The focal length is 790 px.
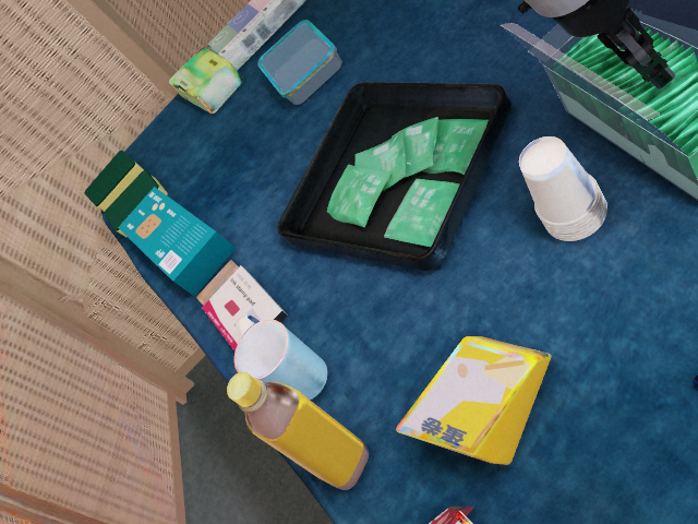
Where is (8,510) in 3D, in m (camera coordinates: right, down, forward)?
(-0.619, 0.451, 1.436)

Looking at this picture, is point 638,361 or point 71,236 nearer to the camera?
point 638,361

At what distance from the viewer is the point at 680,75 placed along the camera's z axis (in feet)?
2.762

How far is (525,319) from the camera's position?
889mm

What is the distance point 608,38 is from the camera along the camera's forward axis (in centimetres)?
78.1

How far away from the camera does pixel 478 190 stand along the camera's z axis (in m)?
1.020

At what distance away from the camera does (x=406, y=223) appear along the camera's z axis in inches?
41.14

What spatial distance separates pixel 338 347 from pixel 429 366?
138 mm

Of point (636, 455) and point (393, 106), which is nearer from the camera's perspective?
point (636, 455)

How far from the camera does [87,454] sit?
67.36 inches

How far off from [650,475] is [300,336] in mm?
480

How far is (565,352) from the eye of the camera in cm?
84.3

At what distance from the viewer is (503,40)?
44.76 inches

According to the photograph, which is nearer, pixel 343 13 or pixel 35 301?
pixel 343 13

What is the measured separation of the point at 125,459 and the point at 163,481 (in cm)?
12.7

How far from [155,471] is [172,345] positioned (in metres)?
0.336

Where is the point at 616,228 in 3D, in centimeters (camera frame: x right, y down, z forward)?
(30.0, -3.7, 88.6)

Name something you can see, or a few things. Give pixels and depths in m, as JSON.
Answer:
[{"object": "green sachet", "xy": [354, 204], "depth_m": 1.102}, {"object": "yellow snack package", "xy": [495, 401], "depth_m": 0.777}, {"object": "black tray", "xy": [386, 117], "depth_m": 1.183}, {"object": "box", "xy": [608, 115], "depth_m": 0.883}]
